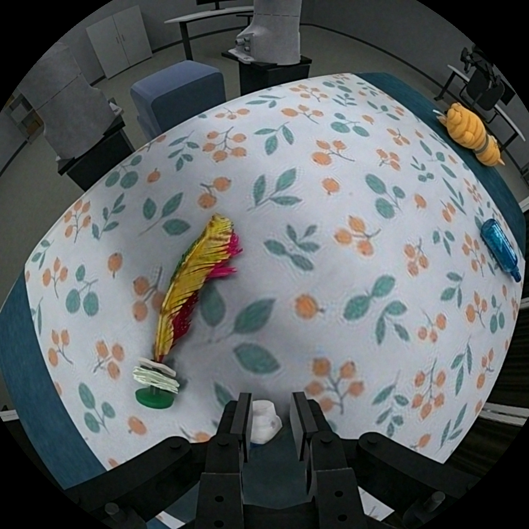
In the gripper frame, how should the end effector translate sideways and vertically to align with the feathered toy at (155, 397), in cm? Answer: The sideways and vertical offset from the gripper's axis to the feathered toy at (155, 397) is 10.1 centimetres left and 3.5 centimetres down.
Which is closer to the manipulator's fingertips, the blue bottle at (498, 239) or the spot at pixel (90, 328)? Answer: Comparing distances from the fingertips to the blue bottle at (498, 239) and to the spot at pixel (90, 328), the shorter one belongs to the spot at pixel (90, 328).
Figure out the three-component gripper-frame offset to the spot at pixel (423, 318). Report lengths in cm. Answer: Using the gripper's own axes, the move from the fingertips to the spot at pixel (423, 318) is 18.5 centimetres right, 1.9 centimetres up and 9.6 centimetres forward.
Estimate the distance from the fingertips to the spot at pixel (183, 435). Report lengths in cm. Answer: Distance from the claw tips to the spot at pixel (183, 435) is estimated at 14.0 centimetres.
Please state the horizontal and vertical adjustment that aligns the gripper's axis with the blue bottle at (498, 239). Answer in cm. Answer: To line the gripper up with the blue bottle at (498, 239) in its own frame, it should move 40.0 centimetres right and 12.7 centimetres up.
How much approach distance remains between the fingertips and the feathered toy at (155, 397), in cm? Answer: Ignoring sideways offset, the feathered toy at (155, 397) is ahead of the fingertips along the approach axis by 4.7 centimetres.
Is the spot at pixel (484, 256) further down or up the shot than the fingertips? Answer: In the shot, the spot at pixel (484, 256) appears further up.
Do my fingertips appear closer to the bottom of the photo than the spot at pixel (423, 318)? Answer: Yes.
